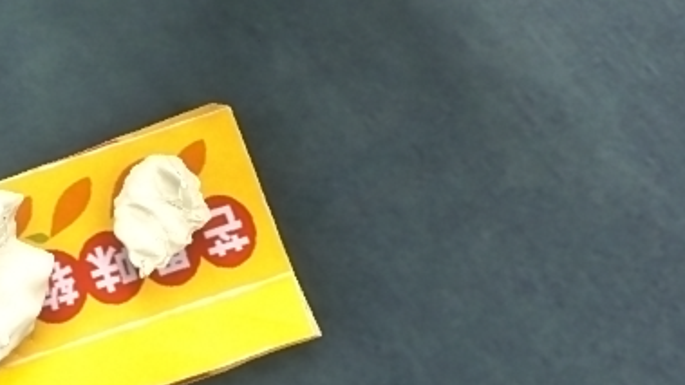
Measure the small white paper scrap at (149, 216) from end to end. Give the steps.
Physical size ≈ 3.0 cm
Endpoints: (122, 242), (194, 175)
Size in pixels = √((194 - 122)² + (242 - 175)²) = 98 px
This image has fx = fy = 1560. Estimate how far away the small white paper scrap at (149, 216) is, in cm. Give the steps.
Distance = focal length · physical size / size in pixels = 1560 · 3.0 / 98 = 47.8 cm
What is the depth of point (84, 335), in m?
0.467
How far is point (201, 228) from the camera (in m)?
0.492
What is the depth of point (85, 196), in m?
0.497
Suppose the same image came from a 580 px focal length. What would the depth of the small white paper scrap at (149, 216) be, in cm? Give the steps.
Distance = focal length · physical size / size in pixels = 580 · 3.0 / 98 = 17.8 cm
